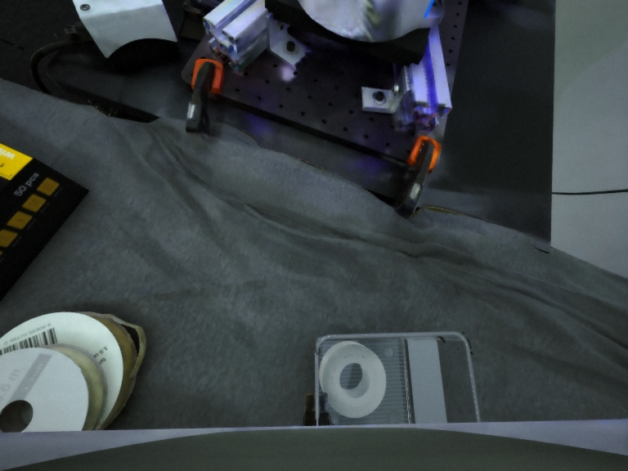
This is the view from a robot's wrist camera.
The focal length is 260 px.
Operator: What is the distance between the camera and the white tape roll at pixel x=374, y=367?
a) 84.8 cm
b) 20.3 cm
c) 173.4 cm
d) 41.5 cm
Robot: b) 20.3 cm
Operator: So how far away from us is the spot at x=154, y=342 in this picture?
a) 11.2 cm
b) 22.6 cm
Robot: b) 22.6 cm
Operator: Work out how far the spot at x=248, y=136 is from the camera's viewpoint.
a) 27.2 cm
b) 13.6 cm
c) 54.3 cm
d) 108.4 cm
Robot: a) 27.2 cm
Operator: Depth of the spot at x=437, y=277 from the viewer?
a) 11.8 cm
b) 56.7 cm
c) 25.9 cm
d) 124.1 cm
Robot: c) 25.9 cm
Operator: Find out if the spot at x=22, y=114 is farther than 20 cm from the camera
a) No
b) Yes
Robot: b) Yes
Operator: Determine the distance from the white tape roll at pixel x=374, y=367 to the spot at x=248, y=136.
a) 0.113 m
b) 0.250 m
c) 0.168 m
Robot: b) 0.250 m
